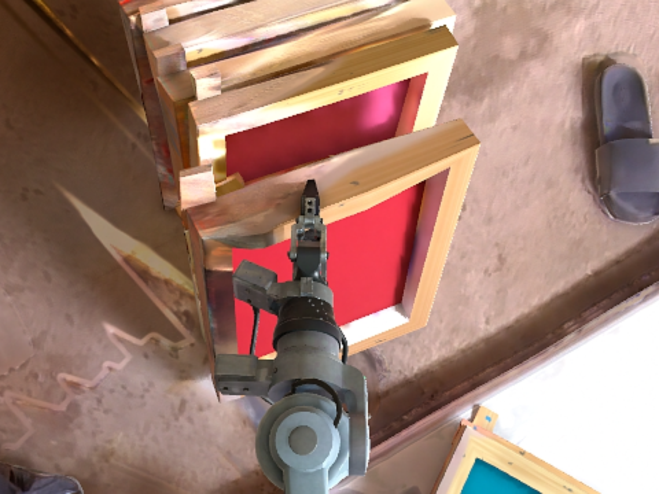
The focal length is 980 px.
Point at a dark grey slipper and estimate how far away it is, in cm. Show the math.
Pixel: (623, 121)
Opposite edges: (630, 64), (634, 224)
Apparent size = sqrt((634 - 630)^2 + (224 - 64)^2) = 160 px
Physical size: about 27.8 cm
Depth = focal length * physical size / apparent size = 980 * 27.8 / 160 = 170.3 cm
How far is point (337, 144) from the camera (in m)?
1.268
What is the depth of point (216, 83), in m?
1.066
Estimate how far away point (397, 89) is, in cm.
120.9
